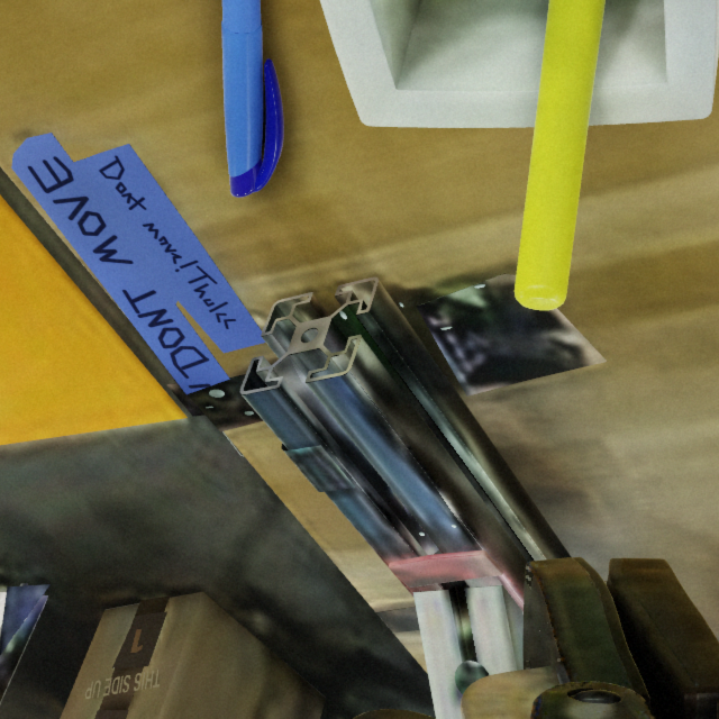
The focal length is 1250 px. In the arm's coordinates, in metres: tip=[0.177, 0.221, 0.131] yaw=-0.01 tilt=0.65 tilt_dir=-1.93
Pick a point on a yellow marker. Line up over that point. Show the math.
Yellow marker: pixel (552, 209)
Where the gripper would land: above the image
Offset right in the image ≈ -0.015 m
Offset up in the image ≈ 0.005 m, ignoring height (the point only appears below the landing spot because of the viewpoint)
Image right, in the arm's axes = (cos(yaw), sin(yaw)) = (cos(-0.01), sin(-0.01)) = (1.000, -0.010)
Image up, in the arm's axes = (-sin(yaw), cos(yaw)) = (0.010, 1.000)
Move = offset right × image right + offset up × image up = -0.015 × (1.000, -0.010) + 0.005 × (0.010, 1.000) = (-0.015, 0.005) m
Target = tip + move = (0.177, 0.221) + (-0.015, 0.005) = (0.162, 0.226) m
Length of the move = √((-0.015)² + 0.005²) = 0.016 m
Lined up before moving (within 0.02 m)? 0.016 < 0.02, so yes
